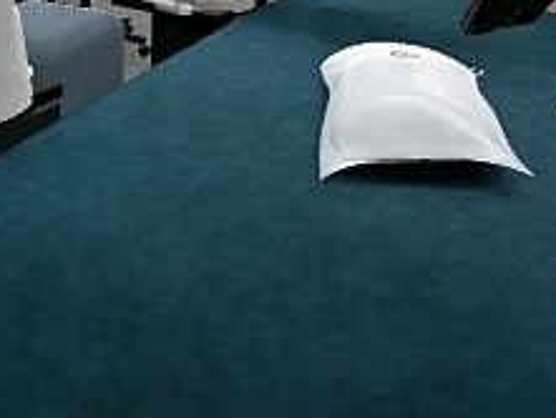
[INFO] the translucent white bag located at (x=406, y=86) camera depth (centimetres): 56
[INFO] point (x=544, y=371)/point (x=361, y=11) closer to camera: point (x=544, y=371)
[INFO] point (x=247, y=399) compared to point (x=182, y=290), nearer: point (x=247, y=399)
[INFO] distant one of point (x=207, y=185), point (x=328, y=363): point (x=207, y=185)
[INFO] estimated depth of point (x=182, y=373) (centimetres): 34
